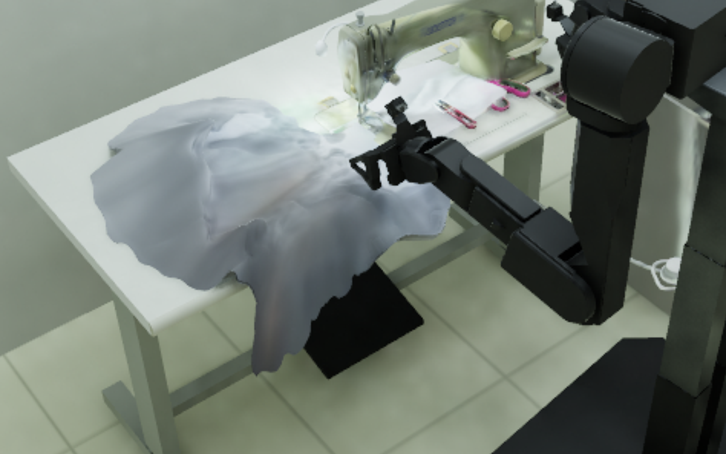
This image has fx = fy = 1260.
distance between the spot at [593, 437] and the beige sewing machine at [402, 37] - 88 centimeters.
the spot at [236, 378] distance from the spot at [546, 240] - 117 centimeters.
Distance (the spot at [490, 49], the spot at [608, 62]) - 85 centimeters.
